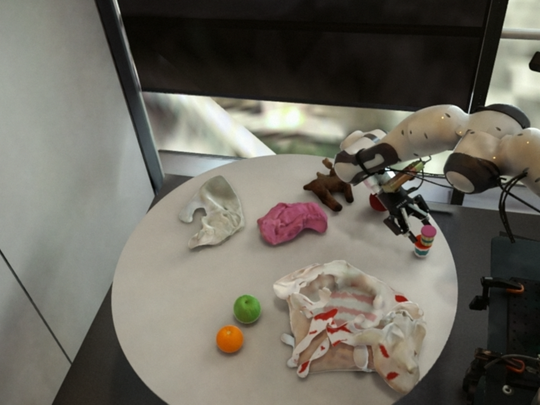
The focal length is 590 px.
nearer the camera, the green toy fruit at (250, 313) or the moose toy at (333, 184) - the green toy fruit
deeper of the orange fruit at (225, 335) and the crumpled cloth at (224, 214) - the crumpled cloth
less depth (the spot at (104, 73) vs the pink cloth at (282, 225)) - the pink cloth at (282, 225)
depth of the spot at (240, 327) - 1.64 m
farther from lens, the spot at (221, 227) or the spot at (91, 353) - the spot at (91, 353)
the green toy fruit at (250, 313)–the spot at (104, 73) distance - 1.36 m
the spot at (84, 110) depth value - 2.34 m
